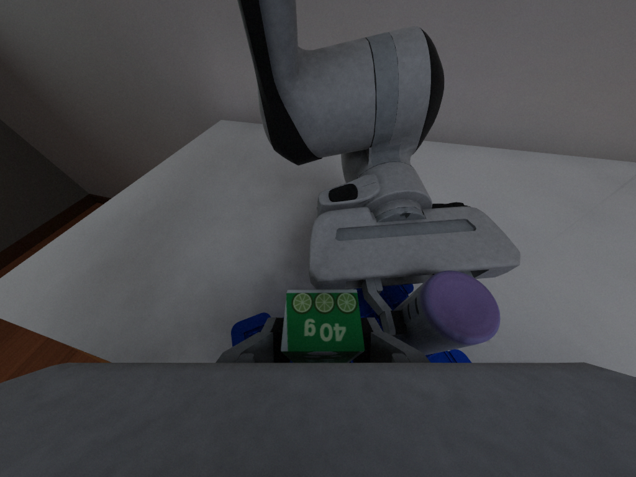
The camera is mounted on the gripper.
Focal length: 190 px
**Has the purple cylinder located at (435, 322) got more than 30 cm of space between it and the camera? Answer yes or no.**
no

**Tell me the distance from the camera to the point at (187, 165). Give it in centimetres.**
58.1 cm

**The point at (176, 16) closer than the point at (356, 256)? Answer yes or no.**
no

**What's the distance to the long box located at (336, 336) from the camera position? Give it in centimetres.**
8.1 cm

**I want to know how far the point at (131, 18) is from the camera. Give it in centimetres.**
60.4 cm

**How far is the point at (307, 120) from where the picture was taken? Give it in centimetres.**
17.6 cm

